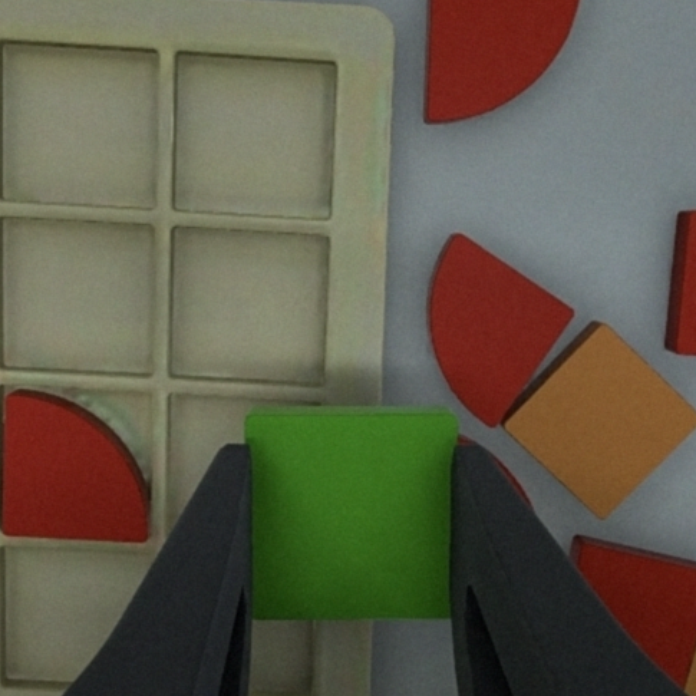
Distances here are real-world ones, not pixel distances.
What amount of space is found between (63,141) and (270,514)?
0.07 metres

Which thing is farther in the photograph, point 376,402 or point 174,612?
point 376,402

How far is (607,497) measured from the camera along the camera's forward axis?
145 millimetres

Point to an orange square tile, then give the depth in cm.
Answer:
(576, 434), 14.3 cm

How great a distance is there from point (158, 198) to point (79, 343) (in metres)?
0.03

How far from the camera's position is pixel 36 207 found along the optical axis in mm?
133

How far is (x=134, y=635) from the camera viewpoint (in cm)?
6.3

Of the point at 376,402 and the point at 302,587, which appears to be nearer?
the point at 302,587

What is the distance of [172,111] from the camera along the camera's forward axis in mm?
132

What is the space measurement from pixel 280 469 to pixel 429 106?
0.07m

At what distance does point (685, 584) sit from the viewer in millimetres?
149

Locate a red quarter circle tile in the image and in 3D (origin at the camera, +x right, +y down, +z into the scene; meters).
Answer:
[515,317], at (0.028, -0.005, 0.140)

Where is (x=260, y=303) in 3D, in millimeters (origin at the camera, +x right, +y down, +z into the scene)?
(-15, -8, 140)

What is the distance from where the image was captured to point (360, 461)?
0.317 feet

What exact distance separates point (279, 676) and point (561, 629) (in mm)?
97

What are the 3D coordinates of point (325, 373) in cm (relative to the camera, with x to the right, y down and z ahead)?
(-0.4, 0.4, 14.0)

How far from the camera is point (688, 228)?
0.457 feet

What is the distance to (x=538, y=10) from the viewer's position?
0.435 ft

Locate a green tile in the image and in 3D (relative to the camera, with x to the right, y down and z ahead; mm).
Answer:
[335, 502], at (-2, 18, 97)
